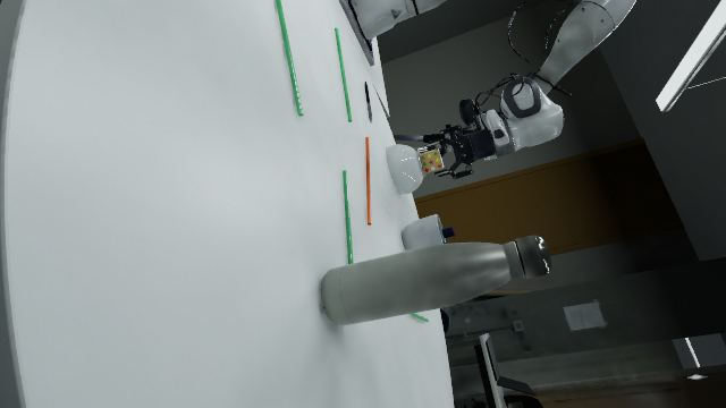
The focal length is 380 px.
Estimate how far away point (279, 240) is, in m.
0.396
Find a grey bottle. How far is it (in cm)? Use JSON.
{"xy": [398, 282], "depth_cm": 41.4}
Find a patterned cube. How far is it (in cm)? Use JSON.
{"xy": [433, 162], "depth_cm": 104.9}
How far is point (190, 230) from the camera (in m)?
0.279
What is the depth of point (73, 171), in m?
0.208
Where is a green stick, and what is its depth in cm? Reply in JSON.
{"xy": [281, 25], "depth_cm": 55.1}
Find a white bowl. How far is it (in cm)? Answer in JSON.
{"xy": [404, 173], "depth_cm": 103.1}
